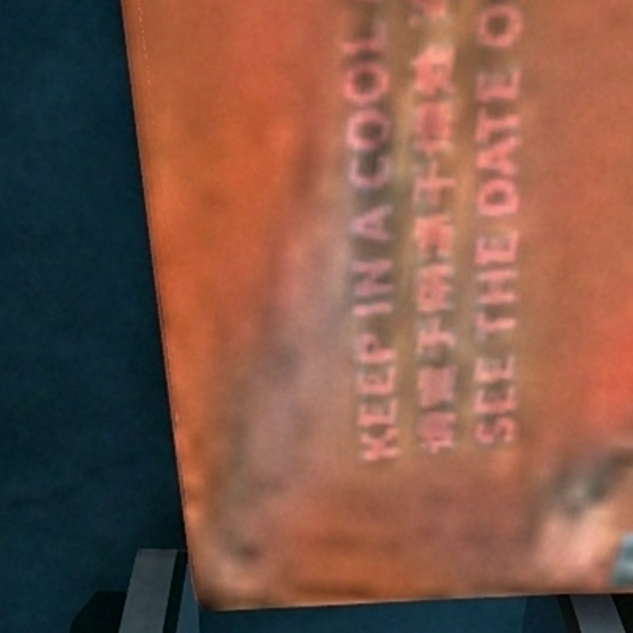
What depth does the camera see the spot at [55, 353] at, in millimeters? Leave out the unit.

150

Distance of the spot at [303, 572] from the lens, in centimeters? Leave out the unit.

10.4

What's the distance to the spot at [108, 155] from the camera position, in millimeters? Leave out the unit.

140

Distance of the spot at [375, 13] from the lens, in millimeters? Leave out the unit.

85

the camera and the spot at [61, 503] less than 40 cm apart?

yes

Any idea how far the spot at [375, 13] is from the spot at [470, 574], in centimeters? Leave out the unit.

5.6

